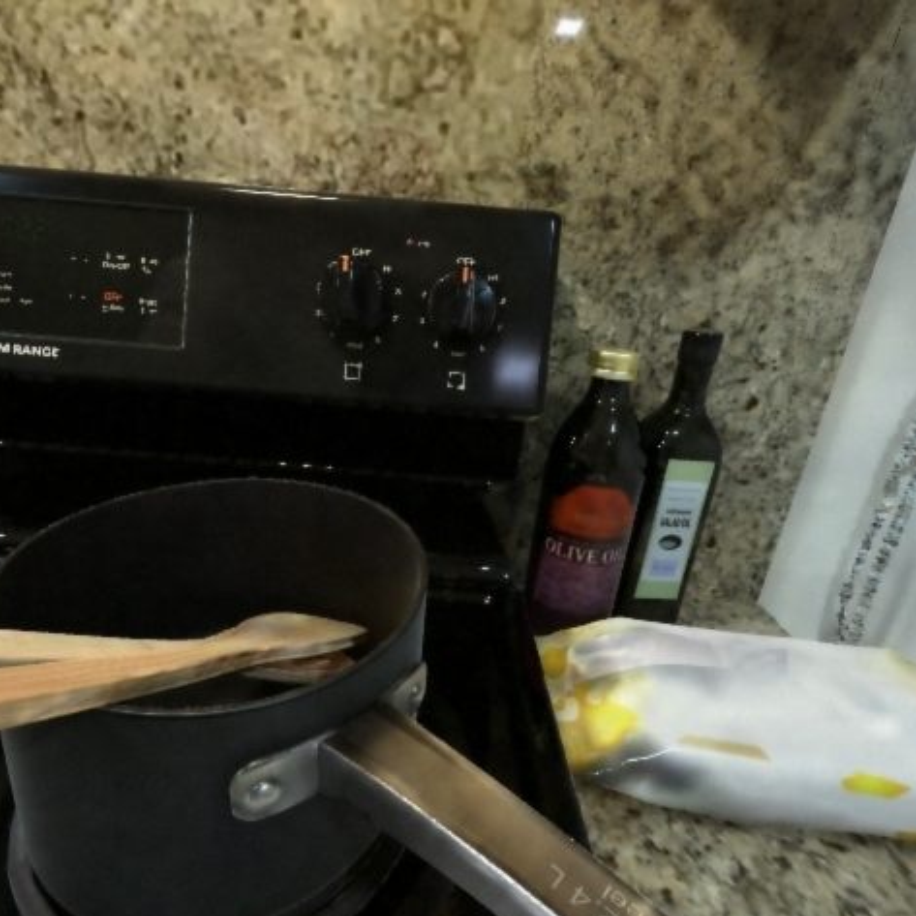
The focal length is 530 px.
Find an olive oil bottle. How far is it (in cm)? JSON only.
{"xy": [583, 461], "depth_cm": 40.6}
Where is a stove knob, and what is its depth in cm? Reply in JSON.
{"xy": [349, 283], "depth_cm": 34.2}
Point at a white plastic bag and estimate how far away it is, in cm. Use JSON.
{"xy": [624, 703], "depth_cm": 33.6}
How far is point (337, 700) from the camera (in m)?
0.17
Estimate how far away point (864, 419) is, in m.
0.50
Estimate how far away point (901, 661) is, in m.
0.39
